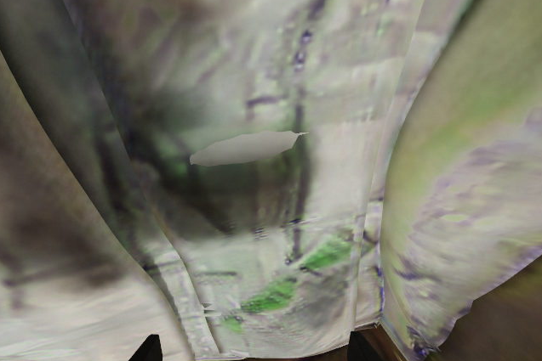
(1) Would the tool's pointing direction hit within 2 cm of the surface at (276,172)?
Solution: nope
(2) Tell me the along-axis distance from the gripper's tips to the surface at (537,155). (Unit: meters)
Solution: 0.019 m
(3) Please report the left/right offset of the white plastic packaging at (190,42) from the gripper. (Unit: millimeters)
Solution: left: 23 mm
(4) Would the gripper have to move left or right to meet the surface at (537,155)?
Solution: right
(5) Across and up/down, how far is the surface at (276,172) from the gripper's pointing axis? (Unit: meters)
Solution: right: 0.012 m, then up: 0.037 m
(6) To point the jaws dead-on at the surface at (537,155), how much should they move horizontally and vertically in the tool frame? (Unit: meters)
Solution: right: 0.095 m, then up: 0.067 m
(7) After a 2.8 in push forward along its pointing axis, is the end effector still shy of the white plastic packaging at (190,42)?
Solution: nope
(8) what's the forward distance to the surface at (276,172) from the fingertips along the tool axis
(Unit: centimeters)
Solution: 6.5 cm
